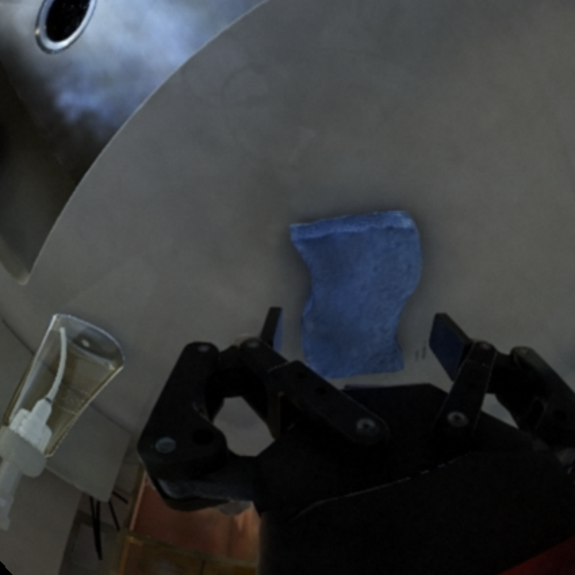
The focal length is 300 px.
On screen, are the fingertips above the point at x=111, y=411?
yes

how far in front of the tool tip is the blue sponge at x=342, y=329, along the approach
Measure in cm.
roughly 0.7cm

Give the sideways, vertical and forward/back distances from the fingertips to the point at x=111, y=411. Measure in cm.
left 27.0cm, down 16.8cm, forward 6.2cm

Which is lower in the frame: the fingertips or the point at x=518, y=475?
the point at x=518, y=475

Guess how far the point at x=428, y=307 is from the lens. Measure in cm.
roughly 19.5cm

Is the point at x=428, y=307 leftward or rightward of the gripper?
right

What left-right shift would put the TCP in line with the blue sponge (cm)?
left 0.7cm

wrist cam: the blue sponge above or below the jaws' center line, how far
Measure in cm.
down 1.1cm

